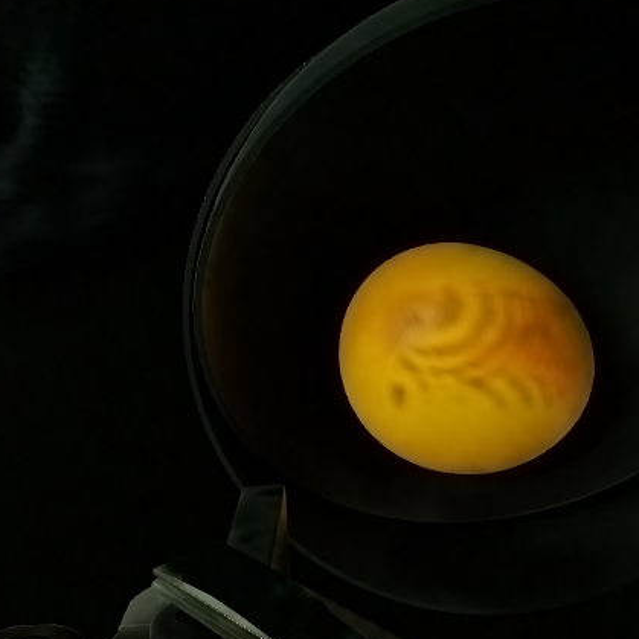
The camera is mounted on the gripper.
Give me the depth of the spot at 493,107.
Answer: 23.9 cm
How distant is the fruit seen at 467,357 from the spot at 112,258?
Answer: 12.9 cm
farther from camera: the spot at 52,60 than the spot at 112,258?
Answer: no
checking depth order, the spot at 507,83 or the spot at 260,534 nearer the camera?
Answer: the spot at 260,534
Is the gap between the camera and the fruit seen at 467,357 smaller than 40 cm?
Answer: yes
